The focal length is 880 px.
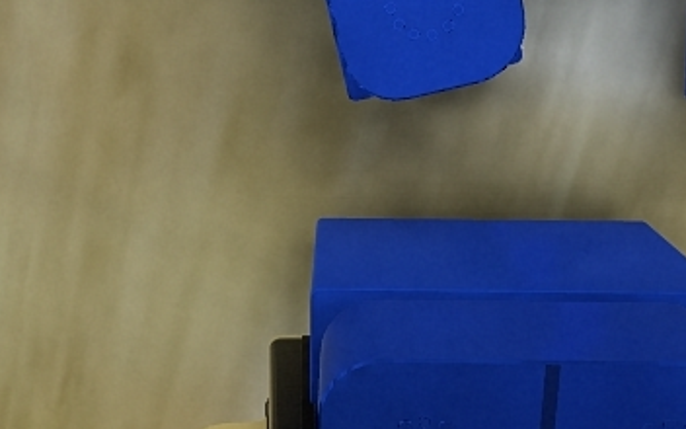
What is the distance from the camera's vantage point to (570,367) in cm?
11.2

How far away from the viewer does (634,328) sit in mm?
122

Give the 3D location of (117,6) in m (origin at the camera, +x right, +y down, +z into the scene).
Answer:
(-0.044, -0.040, 0.173)

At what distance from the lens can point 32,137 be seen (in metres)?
0.18

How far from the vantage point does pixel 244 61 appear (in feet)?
0.57

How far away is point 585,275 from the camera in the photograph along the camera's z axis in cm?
13.8

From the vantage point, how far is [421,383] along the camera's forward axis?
0.369ft

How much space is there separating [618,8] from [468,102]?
0.108ft

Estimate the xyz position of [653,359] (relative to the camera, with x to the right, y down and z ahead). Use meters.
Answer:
(0.040, 0.019, 0.113)

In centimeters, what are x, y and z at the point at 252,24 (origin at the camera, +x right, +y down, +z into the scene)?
(-1.8, -3.7, 17.3)

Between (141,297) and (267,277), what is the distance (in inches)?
1.10

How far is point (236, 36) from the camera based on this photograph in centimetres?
17.3

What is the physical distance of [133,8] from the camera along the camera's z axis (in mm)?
173

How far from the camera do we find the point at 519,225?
6.45 inches
